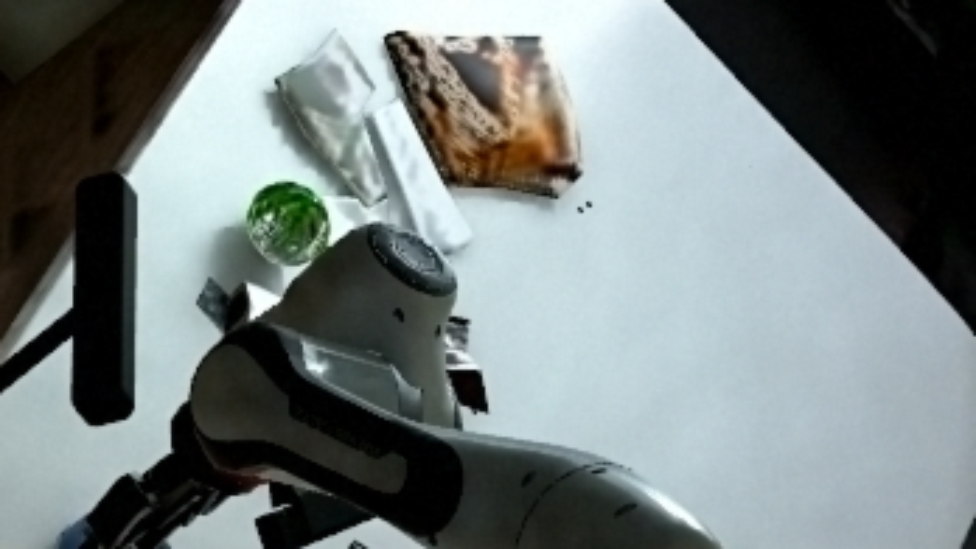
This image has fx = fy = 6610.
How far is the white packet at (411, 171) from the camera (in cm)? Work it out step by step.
True size ≈ 12.5 cm
Edge pixels: (378, 109), (454, 251)
Size in pixels = √((454 - 378)² + (251 - 109)²) = 161 px
Distance = focal length · true size / size in pixels = 6610 · 12.5 / 161 = 513.2 cm
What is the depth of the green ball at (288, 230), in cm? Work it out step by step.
True size ≈ 6.2 cm
Edge pixels: (288, 182), (288, 266)
Size in pixels = 266 - 182 = 84 px
Distance = focal length · true size / size in pixels = 6610 · 6.2 / 84 = 487.9 cm
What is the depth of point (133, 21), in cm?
621.1
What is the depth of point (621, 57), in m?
5.364
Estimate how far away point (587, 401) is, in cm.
510.6
